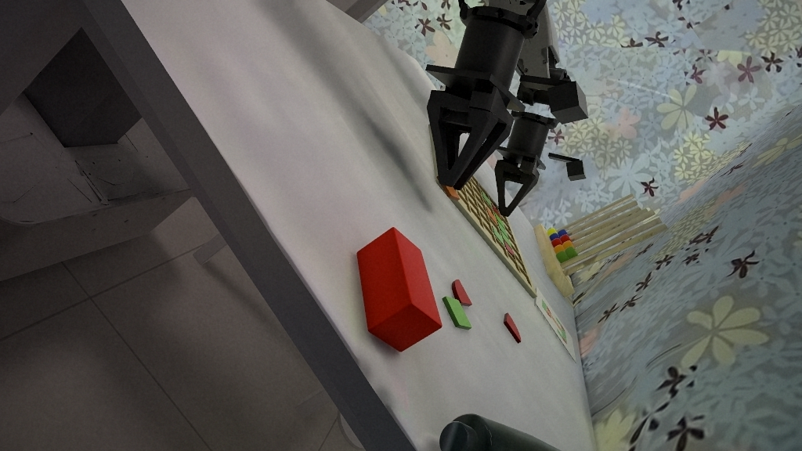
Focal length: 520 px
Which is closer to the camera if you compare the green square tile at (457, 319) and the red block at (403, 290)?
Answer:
red block
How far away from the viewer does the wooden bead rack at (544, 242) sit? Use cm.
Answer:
107.5
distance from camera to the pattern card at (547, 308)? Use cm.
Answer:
73.0
